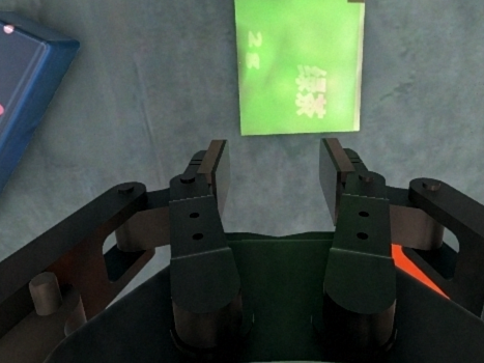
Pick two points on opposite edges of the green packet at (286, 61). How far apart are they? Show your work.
True size ≈ 8.7 cm
Edges: (237, 63), (362, 58)
Size in the image = √((362 - 237)² + (63 - 58)²) = 125 px
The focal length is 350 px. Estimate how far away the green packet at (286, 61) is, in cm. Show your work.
Distance from the camera = focal length × true size / size in the image = 350 × 8.7 / 125 = 24.4 cm
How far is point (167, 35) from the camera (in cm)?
24.5
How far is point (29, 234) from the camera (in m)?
0.290
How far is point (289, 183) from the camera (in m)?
0.275
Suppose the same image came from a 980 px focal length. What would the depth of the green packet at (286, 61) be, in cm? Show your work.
Distance from the camera = focal length × true size / size in the image = 980 × 8.7 / 125 = 68.2 cm
